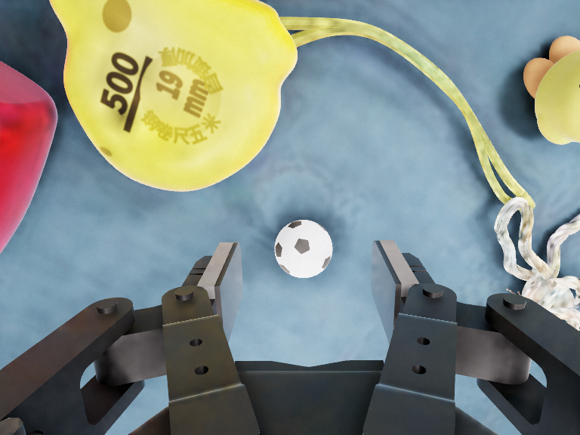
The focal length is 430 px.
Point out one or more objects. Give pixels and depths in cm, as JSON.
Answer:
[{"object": "small white ball", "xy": [295, 251], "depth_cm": 16.1}, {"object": "knotted rope", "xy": [544, 271], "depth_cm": 17.5}]

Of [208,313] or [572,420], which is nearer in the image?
[572,420]

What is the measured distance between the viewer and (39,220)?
18.3 centimetres

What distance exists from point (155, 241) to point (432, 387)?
0.462 ft

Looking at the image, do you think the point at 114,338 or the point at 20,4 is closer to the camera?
the point at 114,338

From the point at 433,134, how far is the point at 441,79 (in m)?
0.02

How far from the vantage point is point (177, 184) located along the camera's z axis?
0.467 ft

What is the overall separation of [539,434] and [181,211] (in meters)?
0.14

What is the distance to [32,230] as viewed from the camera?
0.606ft

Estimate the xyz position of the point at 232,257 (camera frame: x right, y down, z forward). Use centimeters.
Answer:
(-1.9, 1.3, 14.1)

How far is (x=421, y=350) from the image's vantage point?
81mm

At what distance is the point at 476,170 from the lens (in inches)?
6.79

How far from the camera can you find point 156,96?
0.426 feet

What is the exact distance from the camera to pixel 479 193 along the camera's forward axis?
0.576 ft

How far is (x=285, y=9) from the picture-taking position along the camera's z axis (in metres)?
0.15

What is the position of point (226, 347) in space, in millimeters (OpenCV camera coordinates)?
(-12, 25, 83)

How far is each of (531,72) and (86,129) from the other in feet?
0.51

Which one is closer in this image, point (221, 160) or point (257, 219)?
point (221, 160)
